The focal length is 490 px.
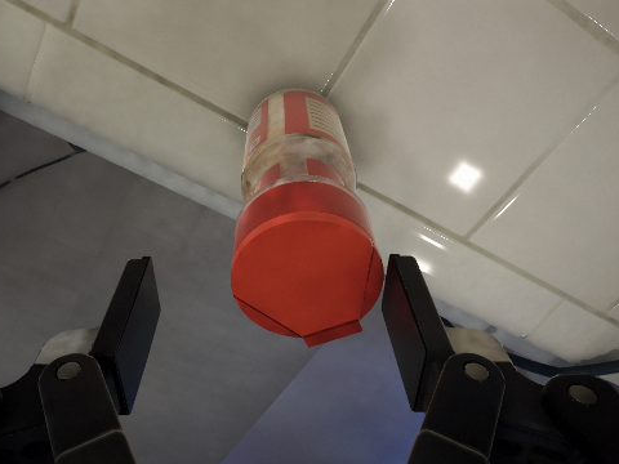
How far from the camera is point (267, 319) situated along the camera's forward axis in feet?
0.481

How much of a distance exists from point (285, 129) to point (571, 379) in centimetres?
12.0

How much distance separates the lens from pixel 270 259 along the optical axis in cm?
13.4

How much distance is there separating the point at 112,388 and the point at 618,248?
27.8cm

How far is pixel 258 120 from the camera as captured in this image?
0.671 feet

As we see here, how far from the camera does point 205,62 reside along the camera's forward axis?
0.700ft

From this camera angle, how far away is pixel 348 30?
0.211 meters

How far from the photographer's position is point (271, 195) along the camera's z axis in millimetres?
144

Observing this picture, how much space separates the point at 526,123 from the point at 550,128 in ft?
0.039

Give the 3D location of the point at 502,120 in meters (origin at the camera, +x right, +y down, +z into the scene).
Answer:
(0.090, -0.052, 0.238)

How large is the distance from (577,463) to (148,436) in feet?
6.560

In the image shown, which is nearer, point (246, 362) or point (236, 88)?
point (236, 88)

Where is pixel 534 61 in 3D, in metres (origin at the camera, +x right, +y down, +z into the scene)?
(0.098, -0.075, 0.224)

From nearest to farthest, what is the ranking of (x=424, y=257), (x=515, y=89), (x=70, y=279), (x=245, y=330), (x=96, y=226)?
(x=515, y=89), (x=424, y=257), (x=96, y=226), (x=70, y=279), (x=245, y=330)

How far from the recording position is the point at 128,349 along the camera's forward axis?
0.372 feet

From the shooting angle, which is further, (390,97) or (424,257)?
(424,257)

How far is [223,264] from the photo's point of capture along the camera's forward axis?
1.409m
